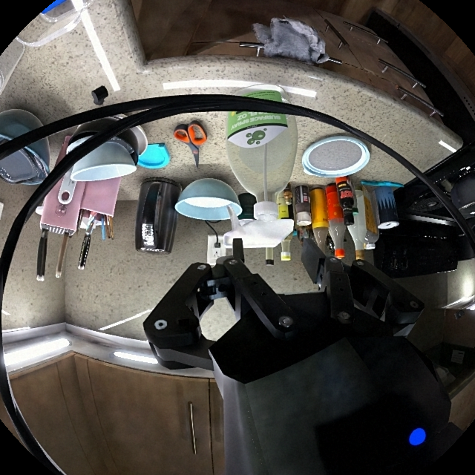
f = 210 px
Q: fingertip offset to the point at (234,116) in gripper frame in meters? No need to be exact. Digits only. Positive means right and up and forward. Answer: -0.03, +0.14, +0.19
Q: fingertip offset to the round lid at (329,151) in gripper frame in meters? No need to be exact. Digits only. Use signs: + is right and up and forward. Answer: +0.21, +0.10, +0.35
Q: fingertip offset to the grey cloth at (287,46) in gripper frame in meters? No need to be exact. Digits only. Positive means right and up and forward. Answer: +0.07, +0.29, +0.21
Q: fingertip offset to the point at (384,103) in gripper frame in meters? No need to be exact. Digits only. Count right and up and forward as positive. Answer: +0.26, +0.21, +0.19
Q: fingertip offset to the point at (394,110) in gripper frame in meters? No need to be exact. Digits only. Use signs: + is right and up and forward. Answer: +0.30, +0.21, +0.20
